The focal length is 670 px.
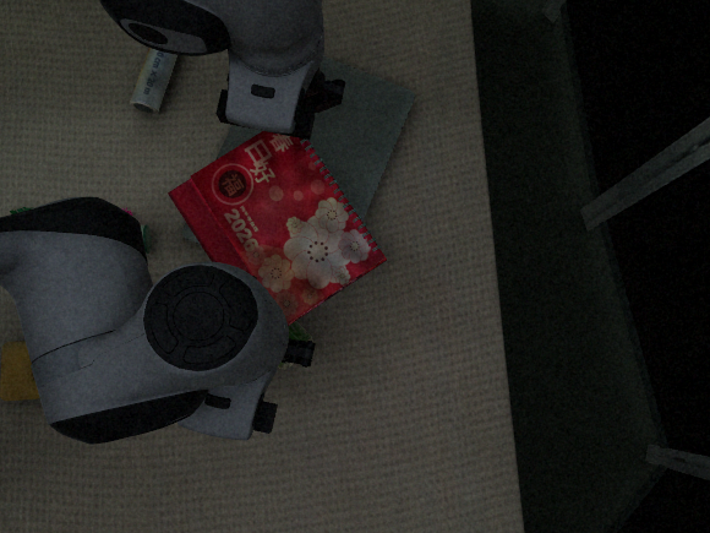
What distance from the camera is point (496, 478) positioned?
33.00 inches

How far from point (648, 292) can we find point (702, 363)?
204 millimetres

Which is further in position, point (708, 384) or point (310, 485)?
point (708, 384)

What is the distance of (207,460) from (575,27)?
1329mm

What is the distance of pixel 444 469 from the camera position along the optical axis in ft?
2.753

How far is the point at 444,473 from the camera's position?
2.751ft

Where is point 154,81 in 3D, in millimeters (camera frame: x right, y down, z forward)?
(-265, -245, 884)

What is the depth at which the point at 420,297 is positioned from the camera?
87.7cm

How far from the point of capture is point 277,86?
1.984ft

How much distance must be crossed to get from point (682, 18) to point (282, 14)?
912 mm

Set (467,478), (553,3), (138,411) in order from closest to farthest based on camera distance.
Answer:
(138,411)
(467,478)
(553,3)

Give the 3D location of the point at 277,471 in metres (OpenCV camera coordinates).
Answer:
(-0.097, 0.256, 0.837)

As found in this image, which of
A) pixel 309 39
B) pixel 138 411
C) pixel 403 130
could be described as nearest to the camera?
pixel 138 411

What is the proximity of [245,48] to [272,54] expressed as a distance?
0.077ft

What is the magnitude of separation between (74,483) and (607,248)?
1222mm

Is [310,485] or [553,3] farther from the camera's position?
[553,3]

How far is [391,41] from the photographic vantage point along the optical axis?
93.9 cm

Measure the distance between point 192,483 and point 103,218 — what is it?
46.5 centimetres

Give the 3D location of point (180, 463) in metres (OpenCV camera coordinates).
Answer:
(-0.218, 0.246, 0.837)

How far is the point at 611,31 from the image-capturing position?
1.408m

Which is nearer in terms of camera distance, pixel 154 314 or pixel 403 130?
pixel 154 314

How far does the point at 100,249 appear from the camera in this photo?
18.70 inches

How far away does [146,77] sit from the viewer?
34.74 inches
